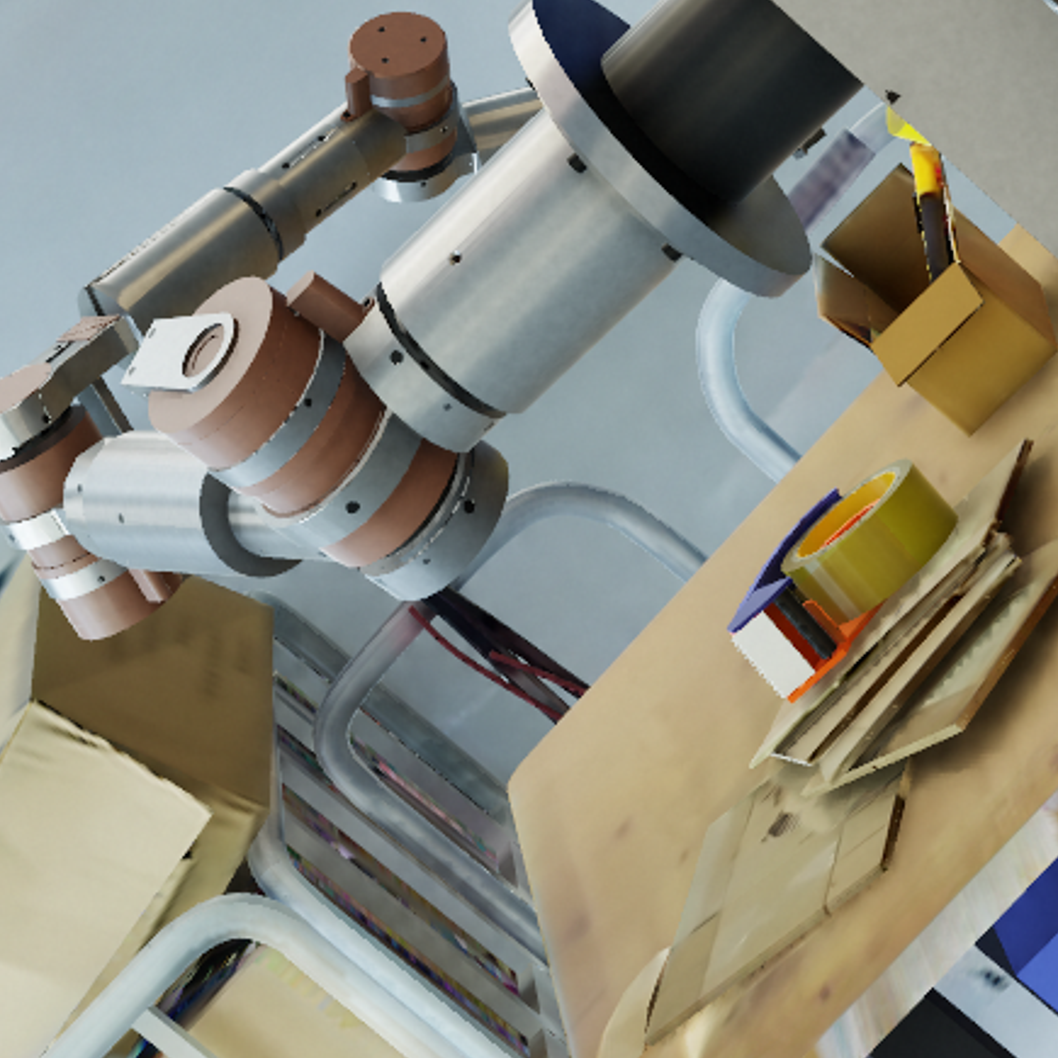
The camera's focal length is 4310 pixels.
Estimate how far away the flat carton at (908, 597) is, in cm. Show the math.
True size ≈ 21.7 cm
Opposite edges: (785, 739), (1026, 464)
Size in the image = √((1026 − 785)² + (739 − 464)²) = 366 px
Distance from the camera = focal length × true size / size in the image = 4310 × 21.7 / 366 = 255.5 cm
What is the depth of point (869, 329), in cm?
272.4
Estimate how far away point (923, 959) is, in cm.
224.7
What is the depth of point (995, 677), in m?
2.342
